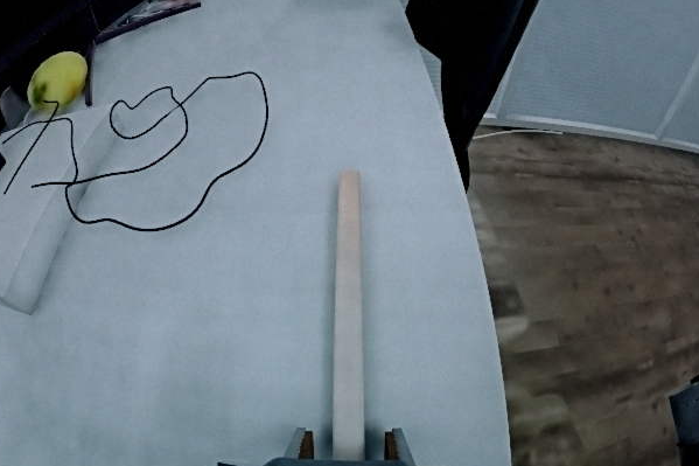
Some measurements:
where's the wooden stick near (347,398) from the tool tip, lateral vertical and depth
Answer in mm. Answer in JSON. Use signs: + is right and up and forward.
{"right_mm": -1, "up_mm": 20, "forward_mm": 7}
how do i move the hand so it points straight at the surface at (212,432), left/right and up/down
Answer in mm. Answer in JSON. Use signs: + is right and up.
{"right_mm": -63, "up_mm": -5}
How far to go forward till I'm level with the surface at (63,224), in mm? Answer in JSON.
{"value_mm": 59}
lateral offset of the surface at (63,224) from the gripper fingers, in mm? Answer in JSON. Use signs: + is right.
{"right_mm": -220}
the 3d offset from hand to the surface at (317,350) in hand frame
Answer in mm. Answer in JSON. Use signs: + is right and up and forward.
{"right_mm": -15, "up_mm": 35, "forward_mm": 30}
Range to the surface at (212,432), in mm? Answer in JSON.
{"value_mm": 121}
